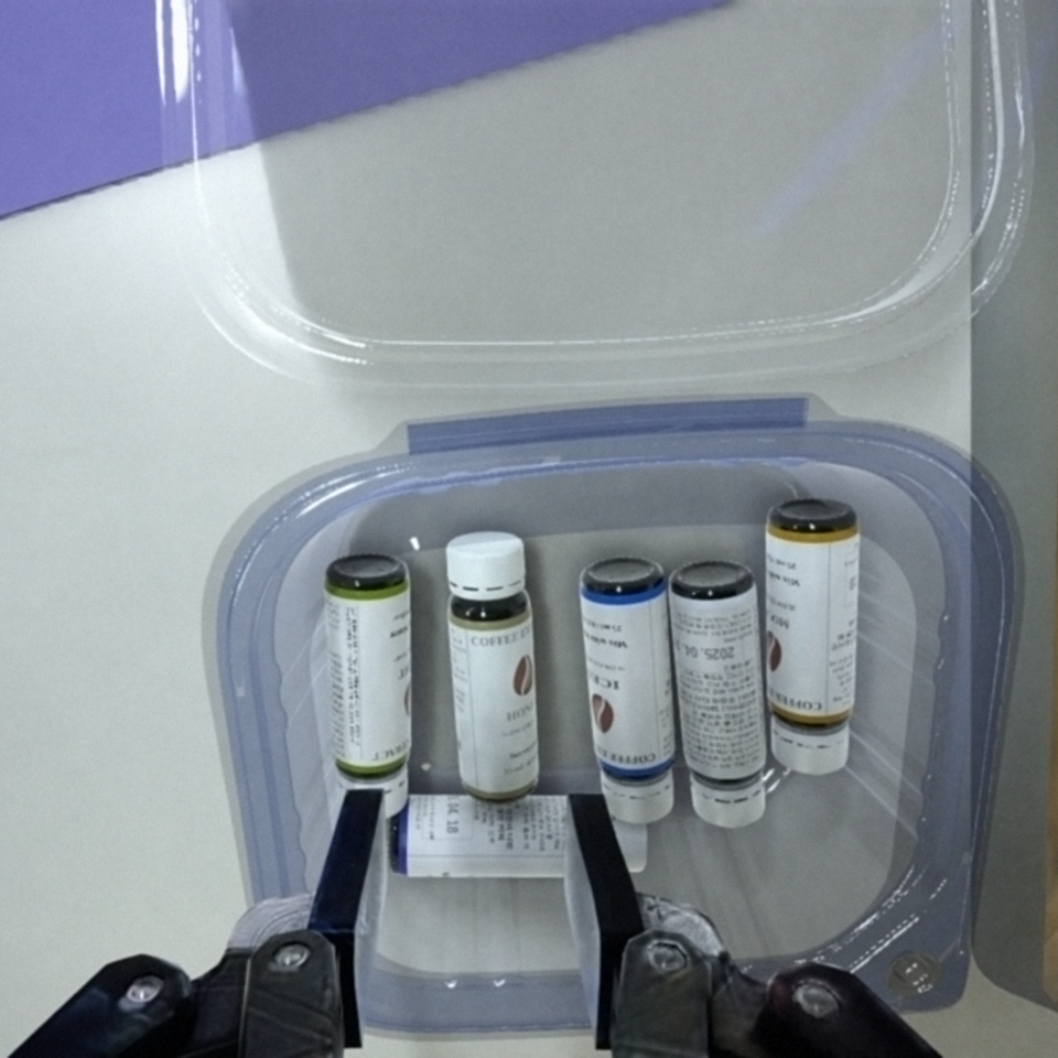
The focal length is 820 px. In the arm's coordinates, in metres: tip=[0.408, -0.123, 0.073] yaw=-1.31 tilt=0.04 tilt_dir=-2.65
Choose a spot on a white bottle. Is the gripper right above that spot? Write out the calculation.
White bottle: at (496, 677)
Spot straight below the gripper: (473, 661)
Error right in the picture ≈ 0.006 m
Error up in the picture ≈ -0.004 m
Picture right, in the arm's axes = (cos(yaw), sin(yaw)) = (cos(-1.31), sin(-1.31)) = (0.258, -0.966)
Picture up, in the arm's axes = (-sin(yaw), cos(yaw)) = (0.966, 0.258)
Move = error right * picture right + error up * picture up = 0.006 * (0.258, -0.966) + (-0.004) * (0.966, 0.258) = (-0.002, -0.007) m
New position = tip + move = (0.408, -0.123) + (-0.002, -0.007) = (0.406, -0.130) m
Length of the move = sqrt((-0.002)^2 + (-0.007)^2) = 0.007 m
Lined up (within 0.02 m)? 0.007 < 0.02, so yes
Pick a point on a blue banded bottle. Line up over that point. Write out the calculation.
Blue banded bottle: at (643, 794)
Spot straight below the gripper: (473, 661)
Error right in the picture ≈ 0.049 m
Error up in the picture ≈ -0.042 m
Picture right, in the arm's axes = (cos(yaw), sin(yaw)) = (cos(-1.31), sin(-1.31)) = (0.258, -0.966)
Picture up, in the arm's axes = (-sin(yaw), cos(yaw)) = (0.966, 0.258)
Move = error right * picture right + error up * picture up = 0.049 * (0.258, -0.966) + (-0.042) * (0.966, 0.258) = (-0.028, -0.058) m
New position = tip + move = (0.408, -0.123) + (-0.028, -0.058) = (0.380, -0.181) m
Length of the move = sqrt((-0.028)^2 + (-0.058)^2) = 0.064 m
Lined up already (within 0.02 m)? 0.064 >= 0.02, so no
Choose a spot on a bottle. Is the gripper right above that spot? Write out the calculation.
Bottle: at (715, 652)
Spot straight below the gripper: (473, 661)
Error right in the picture ≈ 0.066 m
Error up in the picture ≈ 0.003 m
Picture right, in the arm's axes = (cos(yaw), sin(yaw)) = (cos(-1.31), sin(-1.31)) = (0.258, -0.966)
Picture up, in the arm's axes = (-sin(yaw), cos(yaw)) = (0.966, 0.258)
Move = error right * picture right + error up * picture up = 0.066 * (0.258, -0.966) + 0.003 * (0.966, 0.258) = (0.020, -0.063) m
New position = tip + move = (0.408, -0.123) + (0.020, -0.063) = (0.428, -0.186) m
Length of the move = sqrt(0.020^2 + (-0.063)^2) = 0.066 m
Lined up (within 0.02 m)? 0.066 >= 0.02, so no
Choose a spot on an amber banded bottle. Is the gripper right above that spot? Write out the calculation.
Amber banded bottle: at (816, 713)
Spot straight below the gripper: (473, 661)
Error right in the picture ≈ 0.096 m
Error up in the picture ≈ -0.016 m
Picture right, in the arm's axes = (cos(yaw), sin(yaw)) = (cos(-1.31), sin(-1.31)) = (0.258, -0.966)
Picture up, in the arm's axes = (-sin(yaw), cos(yaw)) = (0.966, 0.258)
Move = error right * picture right + error up * picture up = 0.096 * (0.258, -0.966) + (-0.016) * (0.966, 0.258) = (0.009, -0.097) m
New position = tip + move = (0.408, -0.123) + (0.009, -0.097) = (0.417, -0.220) m
Length of the move = sqrt(0.009^2 + (-0.097)^2) = 0.097 m
Lined up (within 0.02 m)? 0.097 >= 0.02, so no
